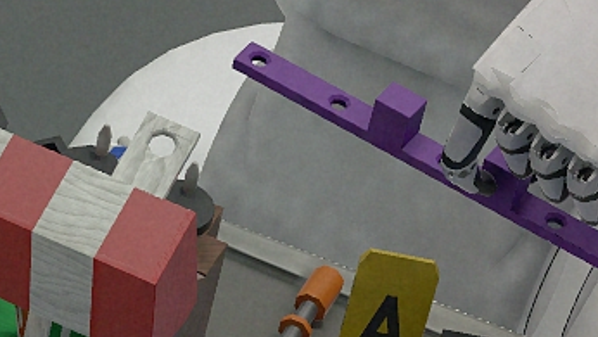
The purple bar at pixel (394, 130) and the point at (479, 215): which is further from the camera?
The point at (479, 215)
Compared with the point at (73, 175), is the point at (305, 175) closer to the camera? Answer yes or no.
No
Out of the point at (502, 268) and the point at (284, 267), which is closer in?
The point at (284, 267)
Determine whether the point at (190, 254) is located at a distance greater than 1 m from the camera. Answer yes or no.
Yes
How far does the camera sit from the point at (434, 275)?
2.24 m
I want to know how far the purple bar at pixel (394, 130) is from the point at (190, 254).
0.15 m
